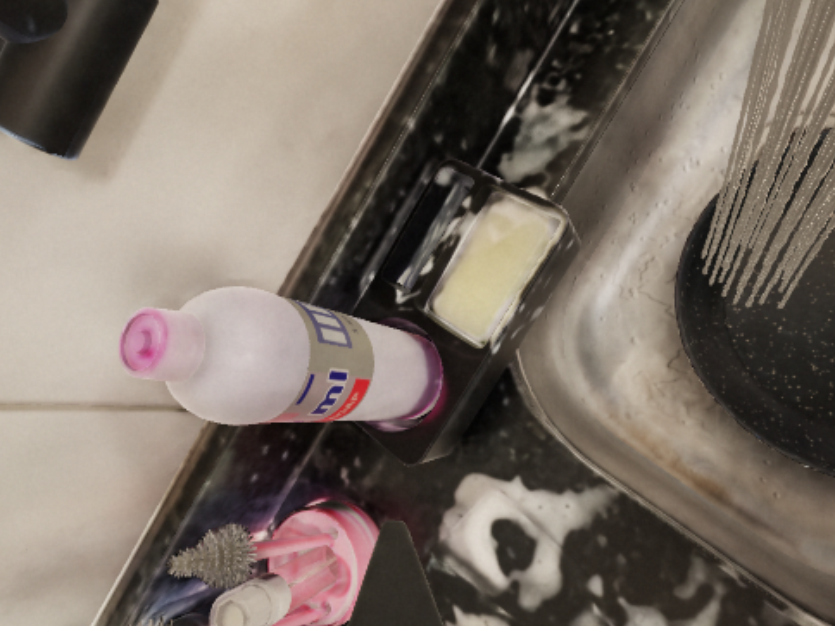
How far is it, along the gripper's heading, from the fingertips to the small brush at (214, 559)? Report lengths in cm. 14.5cm.
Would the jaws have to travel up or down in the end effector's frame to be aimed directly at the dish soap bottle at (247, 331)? It's down.
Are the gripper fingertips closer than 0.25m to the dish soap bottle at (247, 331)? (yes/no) Yes.
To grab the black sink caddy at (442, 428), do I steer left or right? I'm going with right.
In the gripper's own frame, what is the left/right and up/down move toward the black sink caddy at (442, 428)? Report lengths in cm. It's 3.5cm right and 15.2cm down.
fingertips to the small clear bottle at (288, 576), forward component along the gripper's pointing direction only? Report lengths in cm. Roughly 15.3cm ahead of the tips.
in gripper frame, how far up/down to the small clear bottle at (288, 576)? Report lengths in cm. The gripper should go 22.9cm down.
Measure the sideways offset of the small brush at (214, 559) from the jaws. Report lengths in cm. My estimate is 10.9cm left.
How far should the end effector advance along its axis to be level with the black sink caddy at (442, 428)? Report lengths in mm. Roughly 208mm ahead of the tips.
